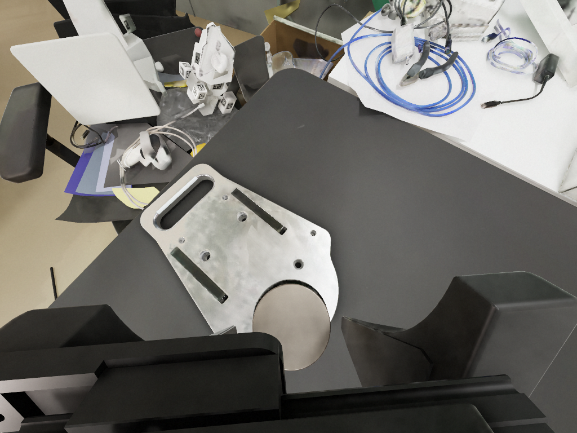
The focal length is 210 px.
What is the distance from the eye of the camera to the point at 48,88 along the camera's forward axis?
19.95 inches

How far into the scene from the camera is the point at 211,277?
0.269m

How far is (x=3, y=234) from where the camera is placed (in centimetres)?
105.3

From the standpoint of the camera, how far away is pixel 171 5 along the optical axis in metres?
0.748

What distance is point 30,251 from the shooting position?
3.371ft

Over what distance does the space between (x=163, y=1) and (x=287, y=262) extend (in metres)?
1.010

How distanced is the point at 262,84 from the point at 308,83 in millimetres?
206

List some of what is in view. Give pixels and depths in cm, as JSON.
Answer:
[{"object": "white panel", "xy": [75, 62], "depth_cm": 47.1}, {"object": "light purple cable coil", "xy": [525, 51], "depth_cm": 45.6}, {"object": "black adapter", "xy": [545, 65], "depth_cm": 42.7}, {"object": "blue cable coil", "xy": [395, 100], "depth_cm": 40.4}, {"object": "silver metal plate", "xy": [265, 256], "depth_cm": 27.8}, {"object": "cutters", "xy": [412, 75], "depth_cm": 43.2}]

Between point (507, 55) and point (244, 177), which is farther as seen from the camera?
point (507, 55)

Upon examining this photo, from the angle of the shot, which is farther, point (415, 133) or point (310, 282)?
point (415, 133)

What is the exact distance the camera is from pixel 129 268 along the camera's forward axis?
291mm

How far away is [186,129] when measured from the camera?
616 millimetres

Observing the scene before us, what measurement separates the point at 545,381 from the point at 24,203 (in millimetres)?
1893

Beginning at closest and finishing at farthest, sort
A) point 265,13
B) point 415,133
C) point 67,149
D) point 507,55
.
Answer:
1. point 415,133
2. point 507,55
3. point 67,149
4. point 265,13

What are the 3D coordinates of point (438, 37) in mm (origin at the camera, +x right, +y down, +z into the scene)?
(319, -381, 455)

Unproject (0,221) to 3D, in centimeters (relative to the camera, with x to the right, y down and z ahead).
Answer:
(-144.9, 2.4, 107.4)

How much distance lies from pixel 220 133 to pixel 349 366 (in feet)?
1.270

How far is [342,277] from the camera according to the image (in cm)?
28.9
